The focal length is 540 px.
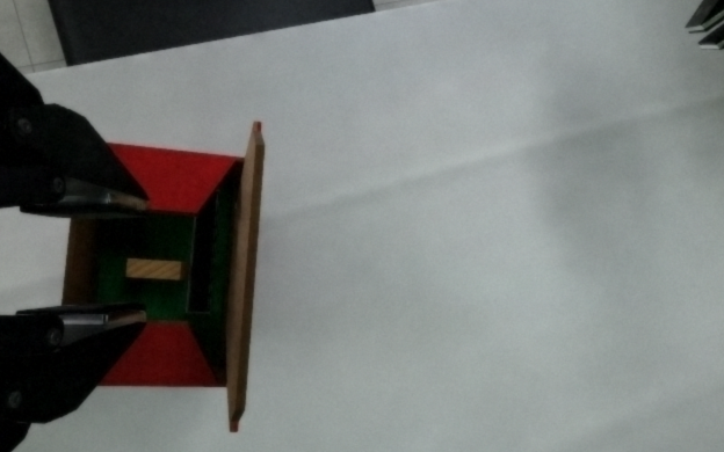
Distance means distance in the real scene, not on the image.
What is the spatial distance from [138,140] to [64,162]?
0.274 meters

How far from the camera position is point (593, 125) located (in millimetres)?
469

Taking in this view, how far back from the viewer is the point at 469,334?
42.7cm

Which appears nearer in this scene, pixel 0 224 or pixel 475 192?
pixel 0 224

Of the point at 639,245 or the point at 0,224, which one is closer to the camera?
the point at 0,224

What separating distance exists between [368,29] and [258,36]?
0.087 metres

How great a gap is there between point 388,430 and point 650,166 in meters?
0.327

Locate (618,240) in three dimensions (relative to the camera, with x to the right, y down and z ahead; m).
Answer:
(0.225, 0.013, 0.468)

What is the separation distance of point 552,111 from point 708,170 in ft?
0.553

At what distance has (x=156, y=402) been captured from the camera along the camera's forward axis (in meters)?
0.366

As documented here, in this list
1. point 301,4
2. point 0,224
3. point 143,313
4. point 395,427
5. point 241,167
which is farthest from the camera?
point 301,4

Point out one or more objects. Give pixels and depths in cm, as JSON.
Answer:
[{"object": "hex key", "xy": [200, 275], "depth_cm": 25.1}]

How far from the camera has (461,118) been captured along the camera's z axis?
17.25 inches

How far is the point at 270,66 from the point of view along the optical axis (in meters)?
0.402

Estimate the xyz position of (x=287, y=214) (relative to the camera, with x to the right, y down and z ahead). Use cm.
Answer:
(-5.6, -0.8, 39.7)

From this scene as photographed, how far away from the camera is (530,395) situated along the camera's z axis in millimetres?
437

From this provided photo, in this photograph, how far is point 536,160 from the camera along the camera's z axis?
0.453 m

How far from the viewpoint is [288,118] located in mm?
402
